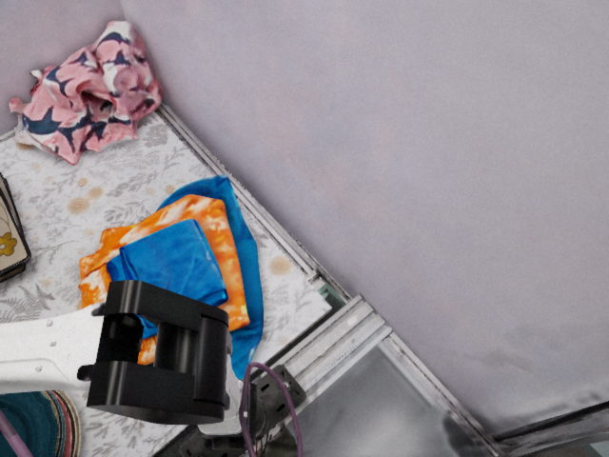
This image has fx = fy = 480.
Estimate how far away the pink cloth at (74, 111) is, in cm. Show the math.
True span ≈ 30.8 cm
Edges: (23, 143), (152, 63)
Span in the image = √((152 − 23)² + (143 − 63)²) = 152 px
Distance from the camera = focal length × true span / span in the image = 480 × 30.8 / 152 = 97.3 cm
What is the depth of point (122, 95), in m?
0.954
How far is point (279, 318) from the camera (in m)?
0.842
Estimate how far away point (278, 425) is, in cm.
75.9
